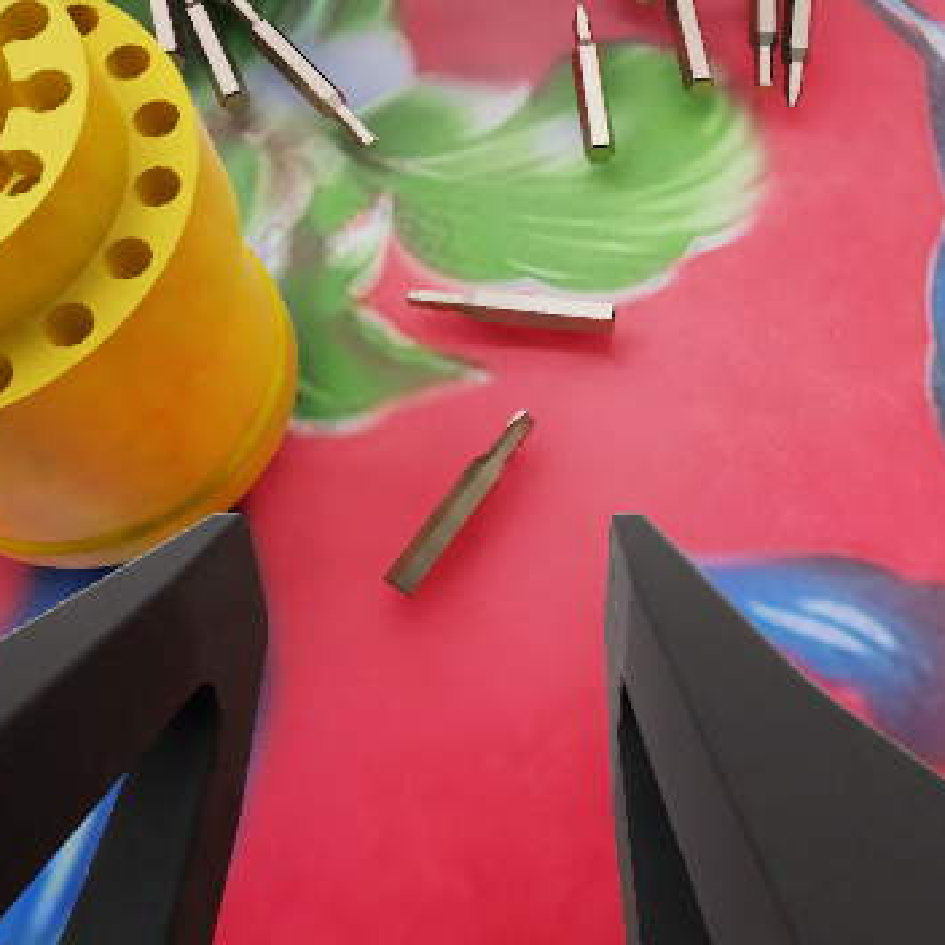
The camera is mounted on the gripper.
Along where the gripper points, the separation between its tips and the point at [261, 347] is 3.2 centimetres.
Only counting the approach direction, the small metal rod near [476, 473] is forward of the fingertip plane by 2.7 centimetres.
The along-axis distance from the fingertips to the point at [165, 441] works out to 1.6 centimetres.
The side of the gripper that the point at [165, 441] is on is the left.
